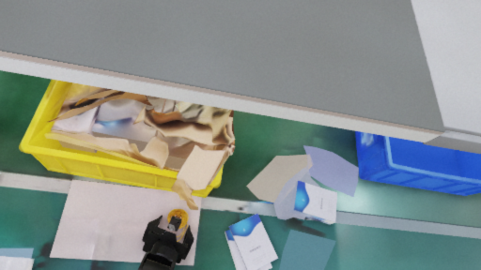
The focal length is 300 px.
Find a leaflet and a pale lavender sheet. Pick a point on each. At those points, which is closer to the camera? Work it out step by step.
Leaflet: at (263, 250), depth ≈ 88.2 cm
Pale lavender sheet: at (336, 167), depth ≈ 104.0 cm
Comparison: 88.2 < 104.0
Closer: leaflet
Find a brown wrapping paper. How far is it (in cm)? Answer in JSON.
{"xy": [216, 121], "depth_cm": 71.4}
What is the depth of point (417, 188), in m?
1.127
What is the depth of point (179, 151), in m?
0.807
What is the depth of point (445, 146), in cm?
53.6
